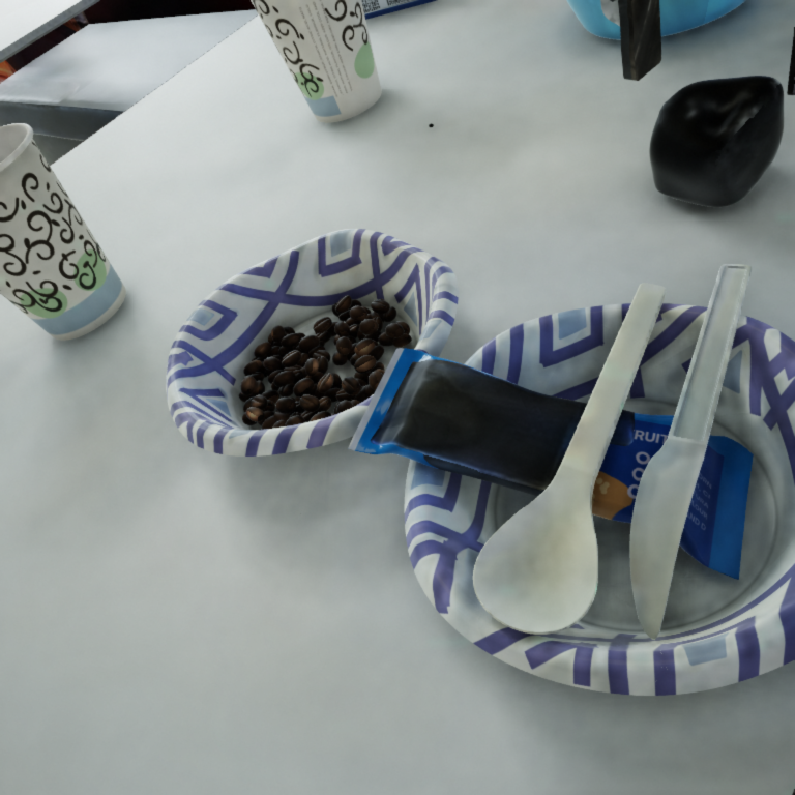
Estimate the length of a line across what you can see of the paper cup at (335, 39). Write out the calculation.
Physical size ≈ 6.9 cm
Edges: (286, 67), (366, 23)
Size in pixels = √((366 - 286)² + (67 - 23)²) = 91 px
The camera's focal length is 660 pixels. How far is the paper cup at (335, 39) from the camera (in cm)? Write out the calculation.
Distance from the camera = focal length × physical size / size in pixels = 660 × 6.9 / 91 = 50.0 cm
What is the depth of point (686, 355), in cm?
25.0
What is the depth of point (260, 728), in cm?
23.2
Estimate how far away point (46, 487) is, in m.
0.354
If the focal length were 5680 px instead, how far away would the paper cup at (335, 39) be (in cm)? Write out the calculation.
Distance from the camera = focal length × physical size / size in pixels = 5680 × 6.9 / 91 = 430.7 cm
